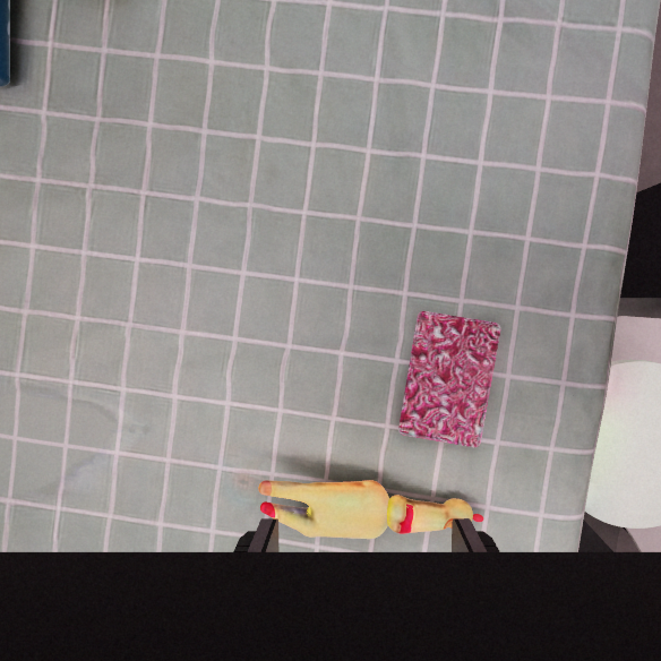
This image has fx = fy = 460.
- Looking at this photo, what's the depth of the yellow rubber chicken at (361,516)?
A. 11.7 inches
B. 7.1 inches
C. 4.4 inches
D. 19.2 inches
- A. 11.7 inches
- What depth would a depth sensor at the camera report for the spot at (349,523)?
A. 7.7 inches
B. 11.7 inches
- B. 11.7 inches
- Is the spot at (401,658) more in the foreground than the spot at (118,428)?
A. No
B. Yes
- B. Yes
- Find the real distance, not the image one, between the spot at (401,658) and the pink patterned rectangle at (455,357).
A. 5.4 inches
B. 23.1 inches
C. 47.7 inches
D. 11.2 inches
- D. 11.2 inches
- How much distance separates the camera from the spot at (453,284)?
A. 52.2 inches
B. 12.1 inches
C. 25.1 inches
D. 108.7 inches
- B. 12.1 inches
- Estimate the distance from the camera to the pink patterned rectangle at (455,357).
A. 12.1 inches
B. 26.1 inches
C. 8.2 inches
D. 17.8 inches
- A. 12.1 inches
